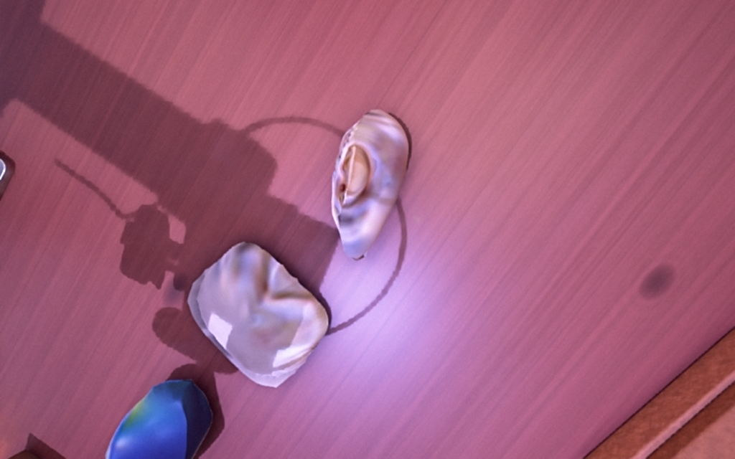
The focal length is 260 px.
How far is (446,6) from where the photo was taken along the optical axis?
180 mm

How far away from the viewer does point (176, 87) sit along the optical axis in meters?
0.214

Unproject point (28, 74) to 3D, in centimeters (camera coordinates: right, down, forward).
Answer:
(-31.1, -14.2, 23.8)

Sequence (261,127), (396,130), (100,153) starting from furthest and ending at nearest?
(100,153) → (261,127) → (396,130)

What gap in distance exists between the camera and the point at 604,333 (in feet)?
0.552

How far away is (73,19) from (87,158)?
4.85 inches

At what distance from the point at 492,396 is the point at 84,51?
0.434m

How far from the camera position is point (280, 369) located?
0.175m

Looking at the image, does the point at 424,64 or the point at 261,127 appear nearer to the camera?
the point at 424,64

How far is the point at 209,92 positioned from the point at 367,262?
7.31 inches

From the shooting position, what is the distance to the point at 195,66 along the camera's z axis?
0.693 ft

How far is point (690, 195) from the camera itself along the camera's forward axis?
159 mm

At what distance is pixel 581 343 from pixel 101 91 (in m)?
0.423

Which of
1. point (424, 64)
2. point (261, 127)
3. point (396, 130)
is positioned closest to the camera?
point (396, 130)

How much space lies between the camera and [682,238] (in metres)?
0.161

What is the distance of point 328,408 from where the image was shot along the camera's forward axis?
0.199m

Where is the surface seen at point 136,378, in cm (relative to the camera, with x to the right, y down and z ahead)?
(-20.1, 12.9, 22.6)

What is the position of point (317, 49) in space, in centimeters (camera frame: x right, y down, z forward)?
(-3.7, -13.5, 19.5)

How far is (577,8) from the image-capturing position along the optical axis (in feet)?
0.549

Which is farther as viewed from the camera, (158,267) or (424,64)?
(158,267)

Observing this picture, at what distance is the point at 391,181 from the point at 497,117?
8.8cm

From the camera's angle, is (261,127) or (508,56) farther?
(261,127)

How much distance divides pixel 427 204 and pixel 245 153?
147 mm
